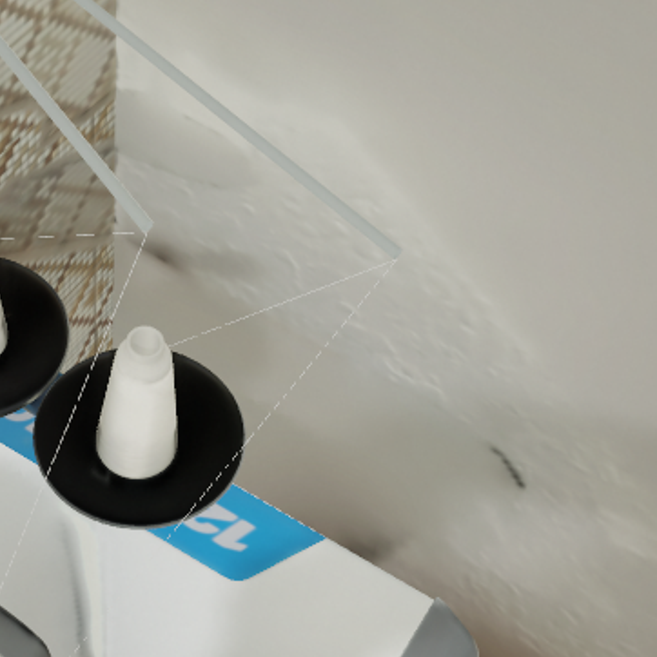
lens-to-white thread cone at 144,367 distance (millimetres)	786
estimated 3D distance, the spot at pixel 193,441 to the white thread cone at 144,367 (millimetres)	123
d(the spot at pixel 11,280, the spot at pixel 39,363) (millimetres)	70
sensor-to-spot at pixel 2,407 distance (millimetres)	895
the spot at pixel 11,280 camera distance (millimetres)	952
true distance the spot at pixel 2,407 to the spot at pixel 182,489 (millimetres)	126
